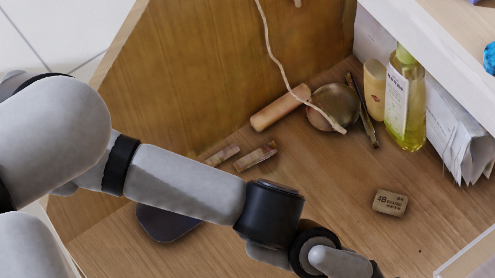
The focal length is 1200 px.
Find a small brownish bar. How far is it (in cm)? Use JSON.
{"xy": [271, 149], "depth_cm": 154.4}
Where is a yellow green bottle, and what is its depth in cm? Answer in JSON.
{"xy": [404, 90], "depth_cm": 141.9}
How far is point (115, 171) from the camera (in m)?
1.22
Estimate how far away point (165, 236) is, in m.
1.49
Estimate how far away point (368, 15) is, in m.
1.48
